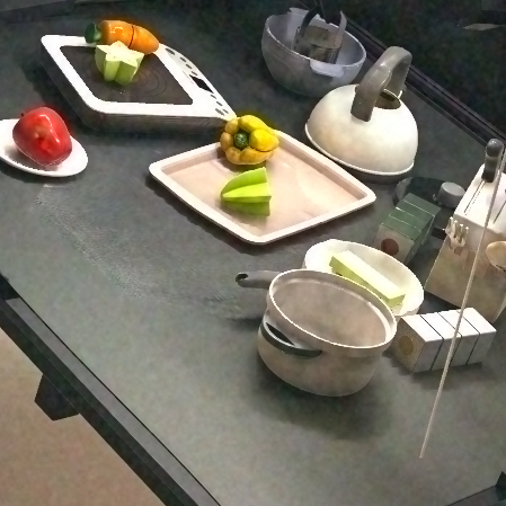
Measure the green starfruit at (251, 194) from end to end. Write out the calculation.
Physical span: about 4.9 cm
Edges: (222, 201), (270, 190)
Span in the image = sqrt((270 - 222)^2 + (201 - 190)^2) = 49 px
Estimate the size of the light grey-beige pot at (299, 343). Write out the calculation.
Physical span: about 10.6 cm
Edges: (267, 305), (378, 360)
Span in the image = sqrt((378 - 267)^2 + (360 - 305)^2) = 124 px
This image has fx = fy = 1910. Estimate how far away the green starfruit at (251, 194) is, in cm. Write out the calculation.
Depth = focal length * physical span / span in the image = 1910 * 4.9 / 49 = 191.0 cm
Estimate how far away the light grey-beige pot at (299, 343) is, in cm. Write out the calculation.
Depth = focal length * physical span / span in the image = 1910 * 10.6 / 124 = 163.3 cm
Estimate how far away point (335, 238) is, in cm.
187.5
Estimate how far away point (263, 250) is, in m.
1.810
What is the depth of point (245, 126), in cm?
190.9
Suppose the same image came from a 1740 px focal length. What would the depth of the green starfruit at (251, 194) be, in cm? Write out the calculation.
Depth = focal length * physical span / span in the image = 1740 * 4.9 / 49 = 174.0 cm
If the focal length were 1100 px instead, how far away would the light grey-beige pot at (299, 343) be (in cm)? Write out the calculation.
Depth = focal length * physical span / span in the image = 1100 * 10.6 / 124 = 94.0 cm
